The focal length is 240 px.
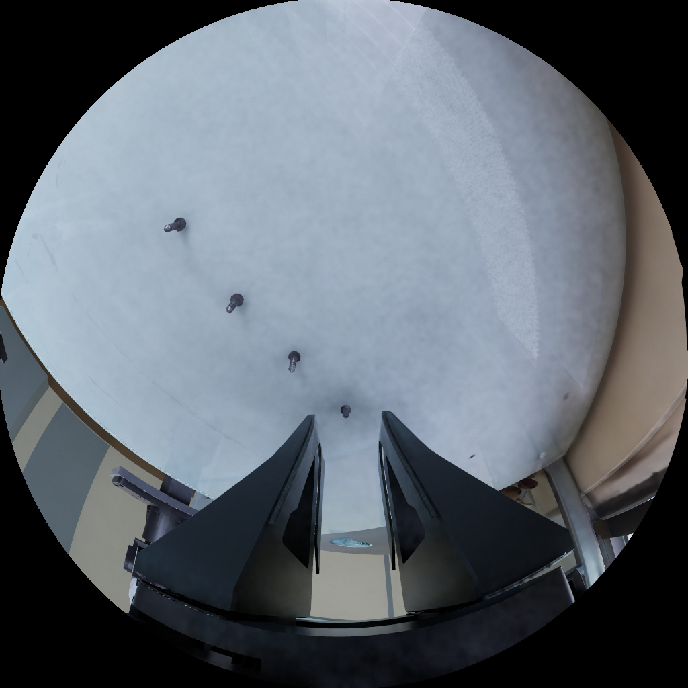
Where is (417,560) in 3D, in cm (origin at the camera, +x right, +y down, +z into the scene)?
(1.9, 5.5, 4.1)

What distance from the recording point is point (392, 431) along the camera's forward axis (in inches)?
2.94

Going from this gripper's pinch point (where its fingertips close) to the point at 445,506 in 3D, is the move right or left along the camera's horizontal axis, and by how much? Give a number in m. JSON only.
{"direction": "right", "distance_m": 0.018}

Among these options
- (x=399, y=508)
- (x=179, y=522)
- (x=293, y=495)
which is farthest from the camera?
(x=179, y=522)

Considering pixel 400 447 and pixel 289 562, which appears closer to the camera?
pixel 289 562

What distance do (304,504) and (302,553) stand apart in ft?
0.063

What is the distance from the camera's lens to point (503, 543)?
2.2 centimetres

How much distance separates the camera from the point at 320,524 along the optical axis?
7.1 centimetres

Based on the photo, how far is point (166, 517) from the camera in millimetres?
208

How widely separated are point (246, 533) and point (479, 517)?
4.2cm

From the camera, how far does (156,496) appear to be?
0.682 ft

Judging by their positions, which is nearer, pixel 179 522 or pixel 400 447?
pixel 400 447

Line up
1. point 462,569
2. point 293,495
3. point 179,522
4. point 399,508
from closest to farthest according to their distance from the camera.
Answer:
point 462,569
point 293,495
point 399,508
point 179,522

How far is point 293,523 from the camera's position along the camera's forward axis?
66 mm

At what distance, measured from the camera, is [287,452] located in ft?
0.204

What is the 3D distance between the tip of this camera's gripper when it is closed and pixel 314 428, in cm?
1.9

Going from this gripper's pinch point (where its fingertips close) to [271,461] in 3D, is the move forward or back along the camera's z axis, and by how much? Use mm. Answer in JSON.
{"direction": "back", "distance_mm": 37}

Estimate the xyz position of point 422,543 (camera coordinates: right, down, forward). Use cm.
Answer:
(1.8, 4.6, 3.9)

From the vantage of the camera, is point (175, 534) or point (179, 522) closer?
point (175, 534)

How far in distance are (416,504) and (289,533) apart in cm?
5.1

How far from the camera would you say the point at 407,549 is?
0.189ft

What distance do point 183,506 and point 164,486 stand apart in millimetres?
54

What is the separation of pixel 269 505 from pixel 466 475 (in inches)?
1.72

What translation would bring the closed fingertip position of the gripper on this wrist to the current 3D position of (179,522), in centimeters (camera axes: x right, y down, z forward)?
(-23.9, 22.4, 12.4)

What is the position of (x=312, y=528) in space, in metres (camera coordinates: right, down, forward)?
(-0.011, 0.065, 0.067)

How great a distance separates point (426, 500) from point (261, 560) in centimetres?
3.3

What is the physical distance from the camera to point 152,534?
17.6cm
